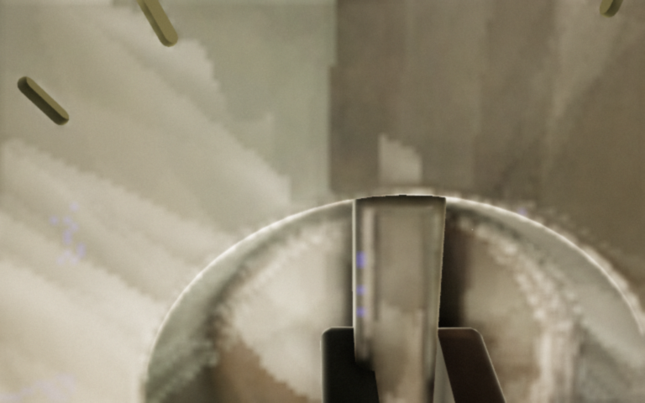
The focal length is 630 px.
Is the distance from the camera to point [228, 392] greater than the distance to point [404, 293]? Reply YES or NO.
YES
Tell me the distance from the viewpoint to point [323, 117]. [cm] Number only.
6.5
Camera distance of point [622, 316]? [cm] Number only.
7.8
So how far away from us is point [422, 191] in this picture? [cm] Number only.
6.8
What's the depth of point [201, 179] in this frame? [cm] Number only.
6.8
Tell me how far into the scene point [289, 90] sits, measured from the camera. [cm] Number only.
6.4
